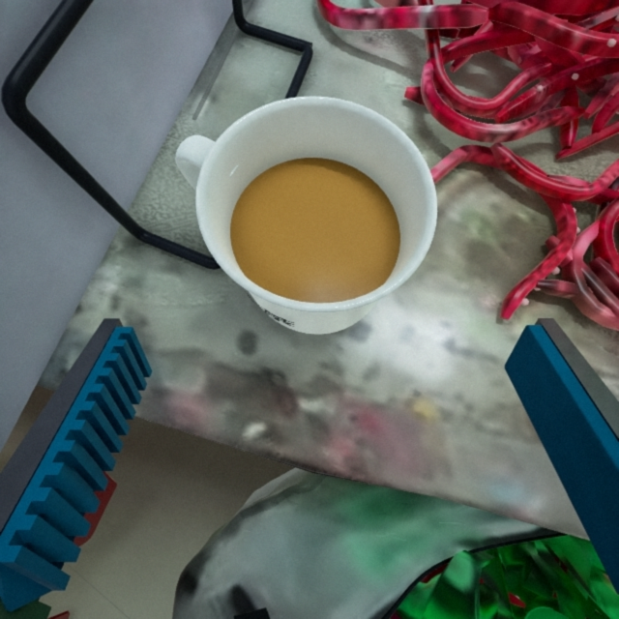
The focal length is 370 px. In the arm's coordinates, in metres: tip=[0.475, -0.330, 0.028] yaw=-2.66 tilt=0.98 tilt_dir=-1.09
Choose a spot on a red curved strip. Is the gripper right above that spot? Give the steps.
Red curved strip: pixel (383, 14)
Where the gripper would land: (319, 375)
Error right in the picture: about 0.036 m
Error up in the picture: about 0.190 m
Picture right, in the arm's axes = (cos(yaw), sin(yaw)) = (cos(-2.66), sin(-2.66)) = (-0.886, -0.463)
Picture up, in the arm's axes = (-sin(yaw), cos(yaw)) = (0.463, -0.886)
Move = error right * picture right + error up * picture up = 0.036 * (-0.886, -0.463) + 0.190 * (0.463, -0.886) = (0.056, -0.185) m
New position = tip + move = (0.475, -0.330) + (0.056, -0.185) = (0.531, -0.515) m
Length of the move = sqrt(0.056^2 + (-0.185)^2) = 0.193 m
Lined up (within 0.02 m)? 0.193 >= 0.02, so no
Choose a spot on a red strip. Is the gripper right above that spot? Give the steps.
Red strip: pixel (561, 212)
Where the gripper would land: (319, 375)
Error right in the picture: about 0.124 m
Error up in the picture: about 0.081 m
Picture right, in the arm's axes = (cos(yaw), sin(yaw)) = (cos(-2.66), sin(-2.66)) = (-0.886, -0.463)
Picture up, in the arm's axes = (-sin(yaw), cos(yaw)) = (0.463, -0.886)
Move = error right * picture right + error up * picture up = 0.124 * (-0.886, -0.463) + 0.081 * (0.463, -0.886) = (-0.072, -0.129) m
New position = tip + move = (0.475, -0.330) + (-0.072, -0.129) = (0.403, -0.459) m
Length of the move = sqrt((-0.072)^2 + (-0.129)^2) = 0.148 m
Lined up (within 0.02 m)? 0.148 >= 0.02, so no
